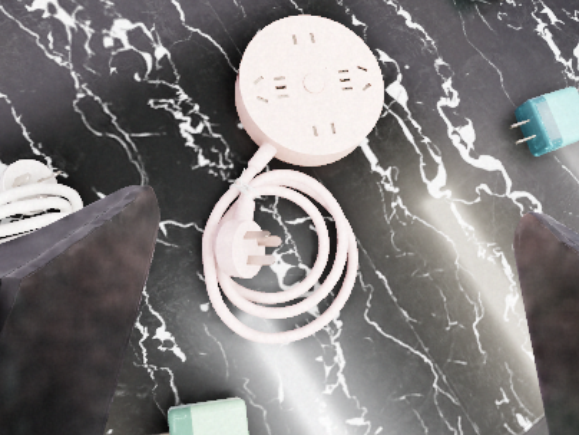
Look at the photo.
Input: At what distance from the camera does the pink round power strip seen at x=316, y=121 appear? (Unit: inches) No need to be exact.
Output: 17 in
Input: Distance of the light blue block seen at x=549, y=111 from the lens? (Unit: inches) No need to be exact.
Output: 19 in
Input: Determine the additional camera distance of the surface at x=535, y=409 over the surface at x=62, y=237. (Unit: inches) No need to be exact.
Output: 14 in
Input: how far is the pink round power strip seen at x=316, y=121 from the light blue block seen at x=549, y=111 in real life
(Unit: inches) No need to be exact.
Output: 7 in
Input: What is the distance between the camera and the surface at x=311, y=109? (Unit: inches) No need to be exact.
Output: 17 in
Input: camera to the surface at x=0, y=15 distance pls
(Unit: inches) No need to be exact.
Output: 18 in
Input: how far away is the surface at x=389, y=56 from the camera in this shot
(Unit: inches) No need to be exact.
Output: 19 in
